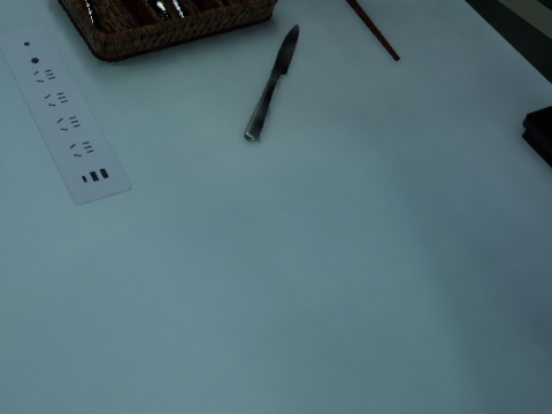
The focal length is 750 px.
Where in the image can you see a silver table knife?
(280, 63)

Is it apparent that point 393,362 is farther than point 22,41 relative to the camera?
No

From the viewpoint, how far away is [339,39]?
3.056ft

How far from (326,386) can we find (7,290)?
0.29 metres

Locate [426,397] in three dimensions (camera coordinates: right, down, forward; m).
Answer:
(0.127, 0.161, 0.640)

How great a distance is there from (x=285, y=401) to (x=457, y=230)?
0.872 ft

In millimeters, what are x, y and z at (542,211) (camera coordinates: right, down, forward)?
(279, 4, 799)

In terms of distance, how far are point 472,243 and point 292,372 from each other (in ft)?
0.79

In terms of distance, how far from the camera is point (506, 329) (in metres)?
0.70

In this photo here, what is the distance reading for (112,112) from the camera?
2.605ft

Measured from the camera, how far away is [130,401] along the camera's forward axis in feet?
1.95

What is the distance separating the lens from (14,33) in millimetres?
845

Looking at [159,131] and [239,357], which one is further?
[159,131]

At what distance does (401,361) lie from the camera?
65.8 cm

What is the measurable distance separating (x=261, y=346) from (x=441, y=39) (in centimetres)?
51.1

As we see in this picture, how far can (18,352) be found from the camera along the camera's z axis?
606mm

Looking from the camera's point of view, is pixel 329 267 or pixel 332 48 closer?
pixel 329 267

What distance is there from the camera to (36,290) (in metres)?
0.65
